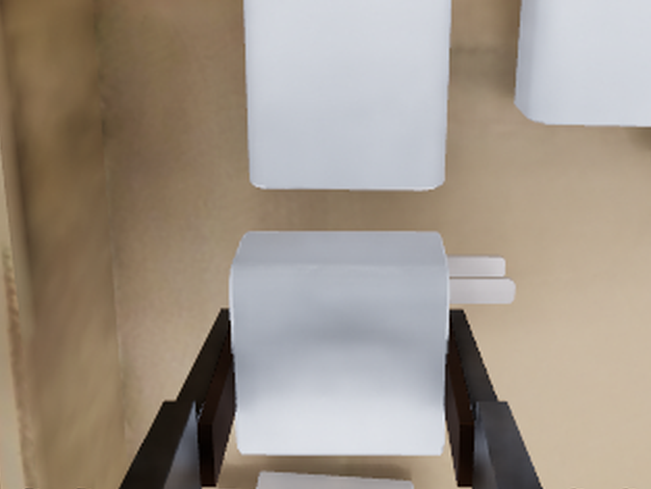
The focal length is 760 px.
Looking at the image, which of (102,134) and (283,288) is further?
(102,134)

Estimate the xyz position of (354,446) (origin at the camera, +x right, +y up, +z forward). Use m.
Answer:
(0.007, -0.047, 0.188)

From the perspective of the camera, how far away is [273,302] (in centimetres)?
17.4

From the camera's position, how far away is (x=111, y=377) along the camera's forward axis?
0.240 metres

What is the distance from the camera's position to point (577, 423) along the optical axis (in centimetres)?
24.9

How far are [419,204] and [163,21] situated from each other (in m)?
0.089

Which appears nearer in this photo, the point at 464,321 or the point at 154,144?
the point at 464,321

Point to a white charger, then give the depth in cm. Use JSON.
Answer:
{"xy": [369, 373], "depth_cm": 18.0}

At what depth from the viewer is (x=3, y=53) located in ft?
0.516

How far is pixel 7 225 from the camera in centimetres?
16.5

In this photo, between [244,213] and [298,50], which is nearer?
[298,50]

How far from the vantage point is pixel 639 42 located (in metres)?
0.175

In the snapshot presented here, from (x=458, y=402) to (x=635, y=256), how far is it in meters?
0.097

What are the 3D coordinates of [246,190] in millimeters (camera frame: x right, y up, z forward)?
(-23, 16, 223)

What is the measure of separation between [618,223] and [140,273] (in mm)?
144

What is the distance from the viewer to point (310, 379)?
181 mm

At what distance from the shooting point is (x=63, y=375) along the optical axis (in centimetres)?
20.2

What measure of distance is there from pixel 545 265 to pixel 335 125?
0.277 feet
